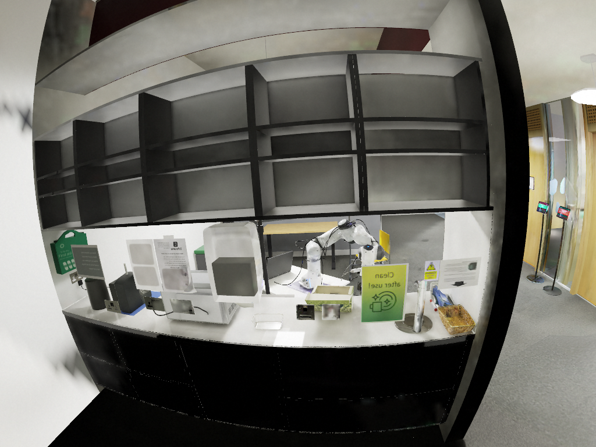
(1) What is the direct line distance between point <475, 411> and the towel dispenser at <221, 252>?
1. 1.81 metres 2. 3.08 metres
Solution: 1
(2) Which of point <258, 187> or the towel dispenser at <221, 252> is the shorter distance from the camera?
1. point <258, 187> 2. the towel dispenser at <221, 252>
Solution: 1
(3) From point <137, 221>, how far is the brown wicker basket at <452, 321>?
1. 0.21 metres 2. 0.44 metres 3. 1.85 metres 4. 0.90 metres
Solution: 3
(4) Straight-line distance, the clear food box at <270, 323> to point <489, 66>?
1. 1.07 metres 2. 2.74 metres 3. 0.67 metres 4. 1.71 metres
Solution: 4
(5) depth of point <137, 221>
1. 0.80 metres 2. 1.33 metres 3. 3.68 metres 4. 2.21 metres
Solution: 2
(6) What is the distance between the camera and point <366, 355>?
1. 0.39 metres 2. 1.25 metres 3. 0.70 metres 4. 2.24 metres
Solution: 2
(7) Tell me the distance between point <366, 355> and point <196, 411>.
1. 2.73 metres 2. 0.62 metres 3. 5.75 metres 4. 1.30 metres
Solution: 4
